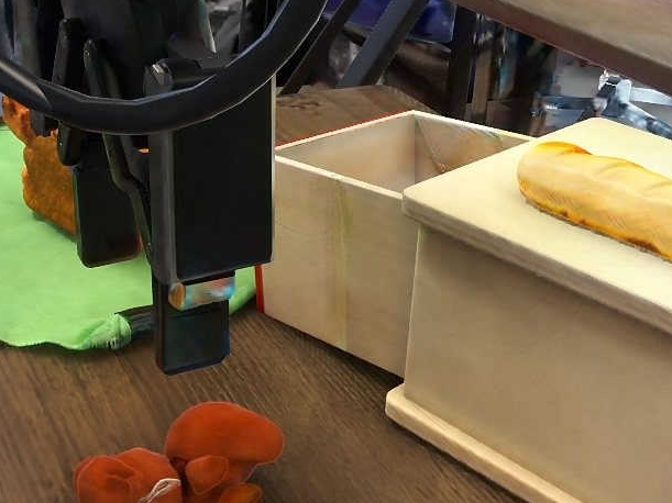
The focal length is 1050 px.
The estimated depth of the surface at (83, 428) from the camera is 46.0 centimeters.
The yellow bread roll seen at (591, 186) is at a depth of 39.1 centimeters.
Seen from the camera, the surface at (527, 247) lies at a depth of 38.3 centimeters.
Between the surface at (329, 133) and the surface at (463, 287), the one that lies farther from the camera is the surface at (329, 133).
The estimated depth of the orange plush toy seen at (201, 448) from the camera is 39.5 centimeters.
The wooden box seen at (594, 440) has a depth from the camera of 39.4 centimeters.
